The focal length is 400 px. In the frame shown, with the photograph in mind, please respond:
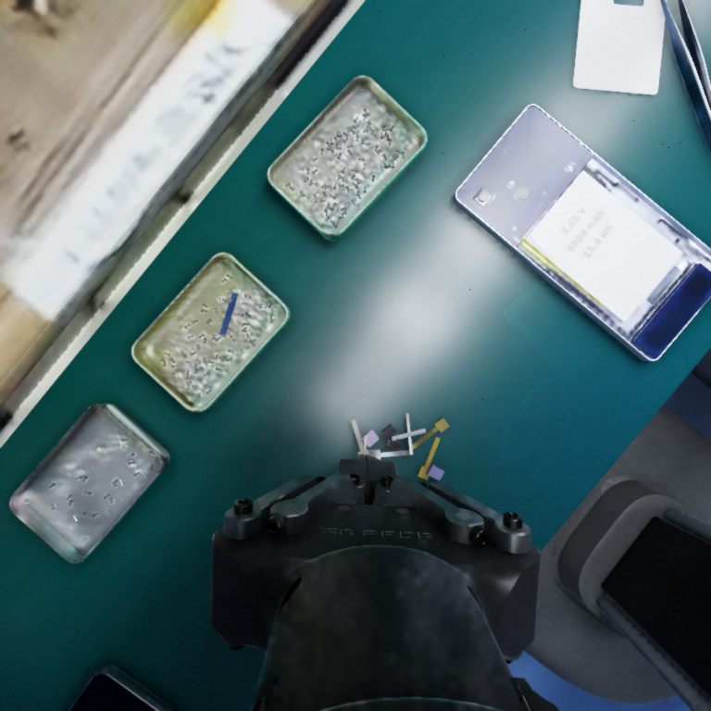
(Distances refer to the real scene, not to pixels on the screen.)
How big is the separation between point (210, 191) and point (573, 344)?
258 millimetres

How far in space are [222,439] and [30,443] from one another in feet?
0.421

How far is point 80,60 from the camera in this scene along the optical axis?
0.226 metres

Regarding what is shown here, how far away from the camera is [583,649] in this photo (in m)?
0.751

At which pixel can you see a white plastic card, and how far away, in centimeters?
(623, 32), 26.0 centimeters

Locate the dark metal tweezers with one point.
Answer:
(697, 94)

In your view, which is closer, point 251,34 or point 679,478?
point 251,34

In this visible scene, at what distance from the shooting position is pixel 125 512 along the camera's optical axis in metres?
0.252

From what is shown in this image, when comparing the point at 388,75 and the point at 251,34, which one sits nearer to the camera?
the point at 251,34

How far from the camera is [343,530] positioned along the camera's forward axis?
0.120 m

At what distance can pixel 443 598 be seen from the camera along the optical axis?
74mm

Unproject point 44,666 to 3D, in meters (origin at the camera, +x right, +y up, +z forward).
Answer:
(-0.206, -0.206, 0.267)

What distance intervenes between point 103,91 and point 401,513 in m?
0.271

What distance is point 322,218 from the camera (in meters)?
0.260

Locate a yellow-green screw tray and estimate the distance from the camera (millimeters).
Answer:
(178, 362), 262 millimeters

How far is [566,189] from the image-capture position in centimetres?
25.5

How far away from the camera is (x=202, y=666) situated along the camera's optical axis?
10.44 inches

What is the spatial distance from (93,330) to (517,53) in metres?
0.333

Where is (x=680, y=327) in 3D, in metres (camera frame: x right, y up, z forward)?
(0.204, 0.018, 0.252)

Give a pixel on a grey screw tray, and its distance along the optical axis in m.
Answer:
[70,517], 0.262 m

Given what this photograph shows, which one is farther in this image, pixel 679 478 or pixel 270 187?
pixel 679 478
